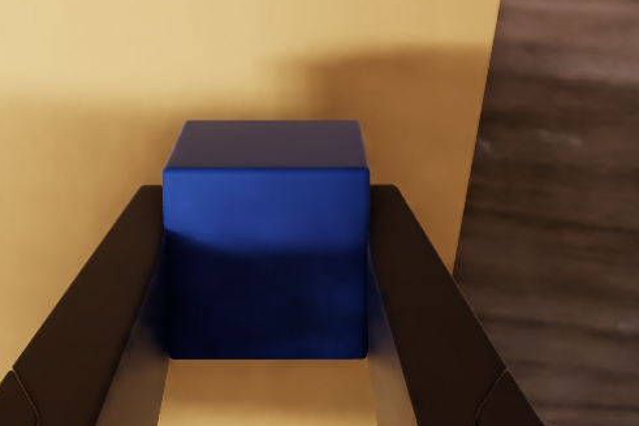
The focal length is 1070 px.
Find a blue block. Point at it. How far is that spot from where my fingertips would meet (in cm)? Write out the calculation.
Where the fingertips would meet: at (251, 210), depth ~ 14.2 cm
Blue block: at (258, 189), depth ~ 12.9 cm
Ahead = object depth - fingertip depth = 12.9 - 14.2 = -1.3 cm
Right of the fingertips ~ 0.1 cm
Down from the fingertips ~ -0.4 cm
Straight-line distance = sqrt(ahead**2 + right**2 + down**2) = sqrt((-1.3)**2 + 0.1**2 + (-0.4)**2) = 1.4 cm
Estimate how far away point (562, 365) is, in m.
0.19
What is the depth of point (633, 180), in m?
0.19
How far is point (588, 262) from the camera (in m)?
0.19
